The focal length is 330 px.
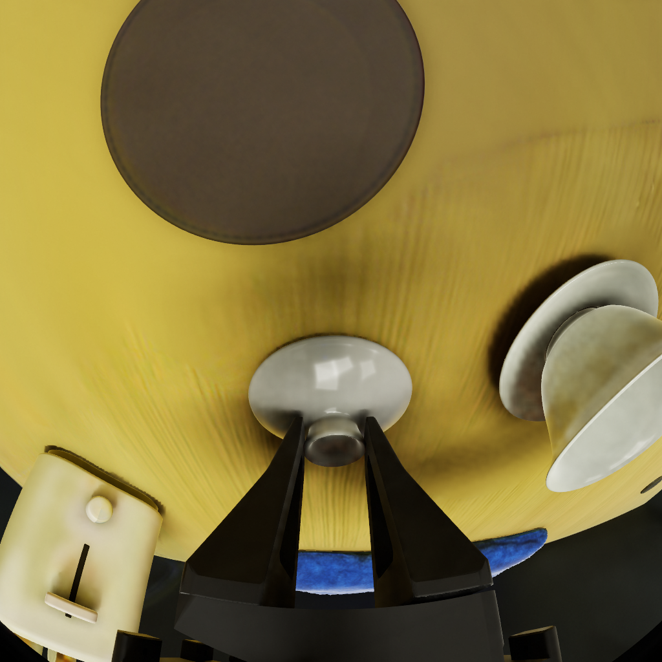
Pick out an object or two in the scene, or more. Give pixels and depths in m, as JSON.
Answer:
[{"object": "white teacup lid", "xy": [313, 376], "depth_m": 0.124}]

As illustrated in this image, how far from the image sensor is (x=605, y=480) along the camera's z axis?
0.262 meters

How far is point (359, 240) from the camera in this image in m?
0.104

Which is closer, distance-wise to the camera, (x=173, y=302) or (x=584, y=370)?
(x=584, y=370)

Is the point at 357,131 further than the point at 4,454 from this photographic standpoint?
No

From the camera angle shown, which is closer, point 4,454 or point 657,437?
point 657,437

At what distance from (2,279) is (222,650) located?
0.601ft

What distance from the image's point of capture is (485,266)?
0.359ft

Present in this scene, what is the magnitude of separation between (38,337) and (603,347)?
0.826ft

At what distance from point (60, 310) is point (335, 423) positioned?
0.138 m

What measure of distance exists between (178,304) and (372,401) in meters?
0.086

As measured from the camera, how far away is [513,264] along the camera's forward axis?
0.109 metres

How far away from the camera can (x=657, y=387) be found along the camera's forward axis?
0.309 ft

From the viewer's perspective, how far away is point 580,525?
1.283 feet

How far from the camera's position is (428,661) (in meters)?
0.039

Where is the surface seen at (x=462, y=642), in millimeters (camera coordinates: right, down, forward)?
(26, 63, 41)

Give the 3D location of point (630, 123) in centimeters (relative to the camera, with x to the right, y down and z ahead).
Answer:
(11.3, -7.8, 6.9)

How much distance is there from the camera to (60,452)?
198 millimetres
